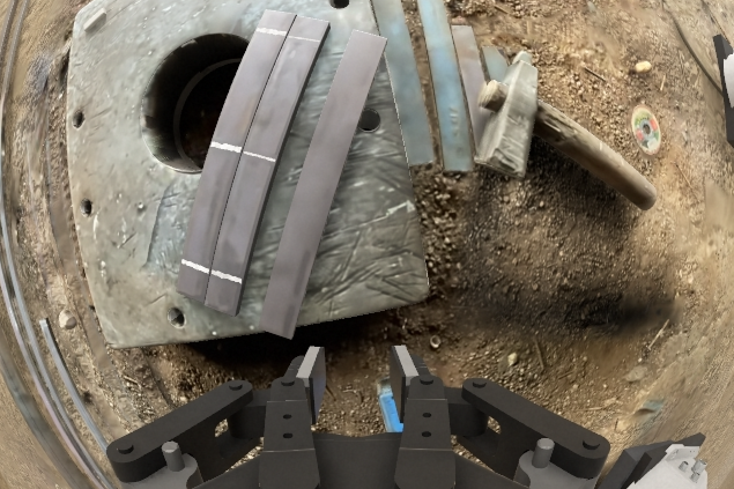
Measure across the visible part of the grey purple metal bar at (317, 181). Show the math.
Real size ≈ 2.5 cm
Endpoints: (299, 176), (337, 188)
Size in pixels = √((337 - 299)² + (188 - 176)²) = 40 px
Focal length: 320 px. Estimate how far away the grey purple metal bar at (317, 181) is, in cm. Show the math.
Distance from the camera = focal length · real size / size in pixels = 320 · 2.5 / 40 = 20.0 cm
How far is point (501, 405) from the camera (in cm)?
8.5
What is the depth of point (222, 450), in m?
0.089
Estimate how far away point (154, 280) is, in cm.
21.1
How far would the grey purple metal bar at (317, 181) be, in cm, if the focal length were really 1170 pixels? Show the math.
Distance from the camera = focal length · real size / size in pixels = 1170 · 2.5 / 40 = 73.1 cm
